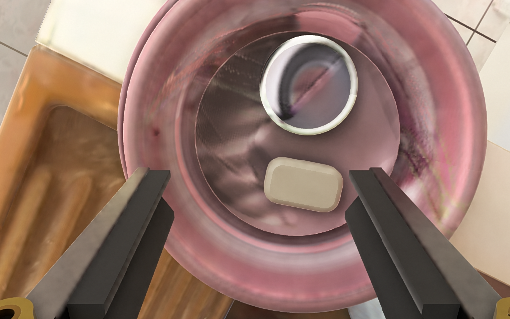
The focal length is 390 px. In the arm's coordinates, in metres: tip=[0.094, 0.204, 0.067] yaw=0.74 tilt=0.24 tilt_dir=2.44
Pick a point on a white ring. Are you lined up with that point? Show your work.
White ring: at (323, 76)
Spot straight below the gripper: (261, 162)
Offset right in the image ≈ 0.031 m
Offset up in the image ≈ 0.045 m
Image right, in the arm's axes = (cos(yaw), sin(yaw)) = (cos(0.74), sin(0.74)) = (0.738, 0.674)
Image up, in the arm's axes = (-sin(yaw), cos(yaw)) = (-0.674, 0.738)
Move = offset right * image right + offset up * image up = 0.031 * (0.738, 0.674) + 0.045 * (-0.674, 0.738) = (-0.007, 0.054) m
Target = tip + move = (0.094, 0.204) + (-0.007, 0.054) = (0.087, 0.258) m
Length of the move = sqrt((-0.007)^2 + 0.054^2) = 0.054 m
Lined up (within 0.02 m)? 0.054 >= 0.02, so no
